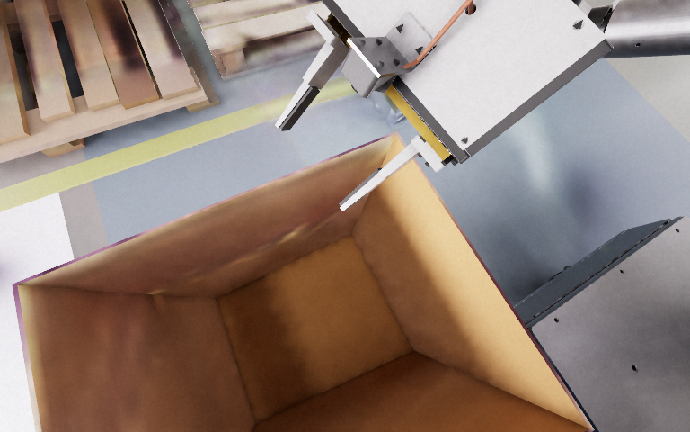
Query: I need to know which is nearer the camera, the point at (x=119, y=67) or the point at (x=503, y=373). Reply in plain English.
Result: I'd say the point at (x=503, y=373).
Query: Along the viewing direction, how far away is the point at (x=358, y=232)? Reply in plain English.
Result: The point at (x=358, y=232) sits about 0.826 m away.
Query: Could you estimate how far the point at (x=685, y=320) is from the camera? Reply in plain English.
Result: The point at (x=685, y=320) sits about 0.543 m away.
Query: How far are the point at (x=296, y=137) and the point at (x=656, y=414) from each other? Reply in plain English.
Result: About 1.169 m.
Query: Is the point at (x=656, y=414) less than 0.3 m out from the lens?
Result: No.
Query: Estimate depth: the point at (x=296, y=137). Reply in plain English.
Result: Its depth is about 1.041 m.
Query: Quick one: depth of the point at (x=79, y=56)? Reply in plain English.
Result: Its depth is about 0.899 m.
